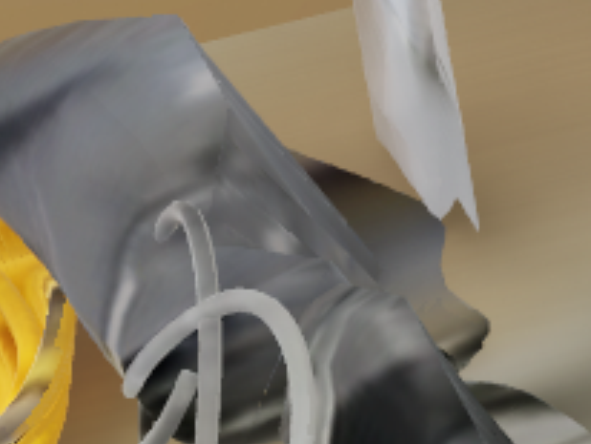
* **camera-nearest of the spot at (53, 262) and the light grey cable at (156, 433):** The light grey cable at (156, 433)
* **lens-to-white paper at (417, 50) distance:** 48 cm
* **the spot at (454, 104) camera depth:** 49 cm
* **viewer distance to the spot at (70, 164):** 47 cm
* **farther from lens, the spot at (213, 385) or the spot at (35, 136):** The spot at (35, 136)
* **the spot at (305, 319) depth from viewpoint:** 43 cm
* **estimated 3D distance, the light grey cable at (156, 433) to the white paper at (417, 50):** 18 cm
